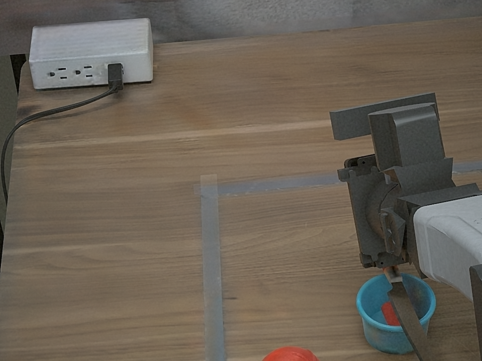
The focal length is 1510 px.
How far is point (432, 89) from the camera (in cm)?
173.2
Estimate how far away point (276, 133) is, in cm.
169.0
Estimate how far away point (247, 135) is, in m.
1.691
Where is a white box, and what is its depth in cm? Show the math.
Location: (89, 51)
Edges: (29, 62), (152, 53)
Span in pixels = sqrt((152 - 29)^2 + (62 - 53)^2) = 123 px
Physical span: about 14.3 cm
Depth = focal length * physical span / span in pixels = 1510 * 14.3 / 123 = 175.6 cm
